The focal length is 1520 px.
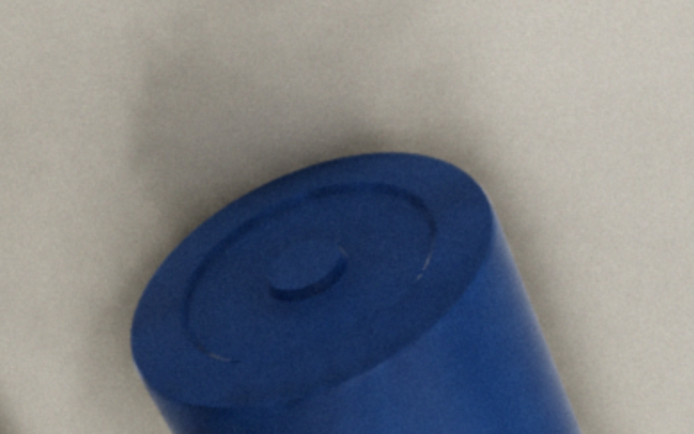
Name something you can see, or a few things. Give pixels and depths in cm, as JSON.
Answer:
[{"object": "large blue cylinder", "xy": [305, 408], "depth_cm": 11.7}]

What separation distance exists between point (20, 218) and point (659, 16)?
63 millimetres

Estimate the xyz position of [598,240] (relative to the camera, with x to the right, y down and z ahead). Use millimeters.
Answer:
(25, 2, 151)

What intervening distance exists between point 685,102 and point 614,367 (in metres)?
0.03

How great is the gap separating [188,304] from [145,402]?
2.9 centimetres

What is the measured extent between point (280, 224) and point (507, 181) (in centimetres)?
2.4

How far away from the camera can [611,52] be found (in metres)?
0.14

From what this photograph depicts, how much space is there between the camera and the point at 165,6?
13.4cm

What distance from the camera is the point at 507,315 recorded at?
4.90 inches

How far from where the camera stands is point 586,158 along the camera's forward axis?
0.479 feet

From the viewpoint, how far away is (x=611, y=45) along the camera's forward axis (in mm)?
140

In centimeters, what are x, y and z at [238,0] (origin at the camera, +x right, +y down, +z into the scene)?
(-1.0, -1.9, 13.5)

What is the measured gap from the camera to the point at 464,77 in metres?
0.14

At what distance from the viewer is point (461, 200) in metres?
0.13

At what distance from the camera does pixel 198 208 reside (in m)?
0.15
